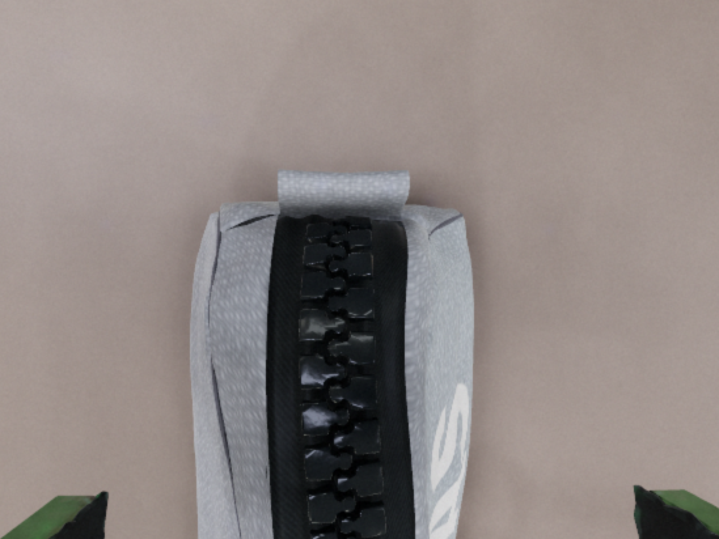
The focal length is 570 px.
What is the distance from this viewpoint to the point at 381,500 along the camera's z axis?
110 millimetres

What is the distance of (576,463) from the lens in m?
0.210

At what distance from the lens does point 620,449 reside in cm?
21.0

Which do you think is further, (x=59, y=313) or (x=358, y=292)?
(x=59, y=313)

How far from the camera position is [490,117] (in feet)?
0.606

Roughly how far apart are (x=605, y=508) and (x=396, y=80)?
168mm

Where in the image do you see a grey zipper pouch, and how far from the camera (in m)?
(360,322), 0.109 m

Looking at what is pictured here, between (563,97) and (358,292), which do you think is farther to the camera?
(563,97)

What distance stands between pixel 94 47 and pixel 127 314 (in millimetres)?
87

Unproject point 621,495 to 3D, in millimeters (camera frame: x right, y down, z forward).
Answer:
(93, 80, 213)

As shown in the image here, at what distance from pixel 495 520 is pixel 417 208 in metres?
0.123

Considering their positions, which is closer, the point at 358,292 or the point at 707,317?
the point at 358,292

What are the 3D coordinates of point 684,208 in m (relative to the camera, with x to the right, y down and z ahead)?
(0.107, -0.021, 0.195)

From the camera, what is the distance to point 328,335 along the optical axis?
109 millimetres

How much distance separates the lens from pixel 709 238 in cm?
19.8

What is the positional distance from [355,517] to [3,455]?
15.2 cm

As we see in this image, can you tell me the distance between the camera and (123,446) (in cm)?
19.6

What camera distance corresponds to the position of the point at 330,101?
0.180 metres
